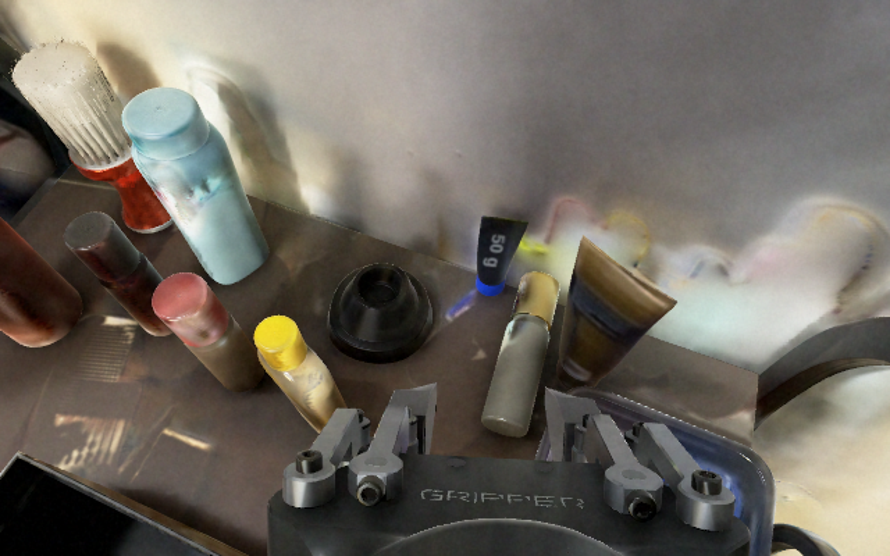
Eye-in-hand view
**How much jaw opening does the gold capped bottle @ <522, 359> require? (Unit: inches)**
1.2 inches

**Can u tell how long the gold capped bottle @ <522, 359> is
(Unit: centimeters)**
8.5 centimeters

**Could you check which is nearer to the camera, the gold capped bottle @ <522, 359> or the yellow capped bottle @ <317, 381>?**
the yellow capped bottle

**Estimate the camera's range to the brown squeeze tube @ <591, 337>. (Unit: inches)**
13.9 inches

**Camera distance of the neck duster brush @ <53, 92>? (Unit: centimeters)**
36.1 centimeters

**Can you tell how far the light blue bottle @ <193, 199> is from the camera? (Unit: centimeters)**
37.7 centimeters

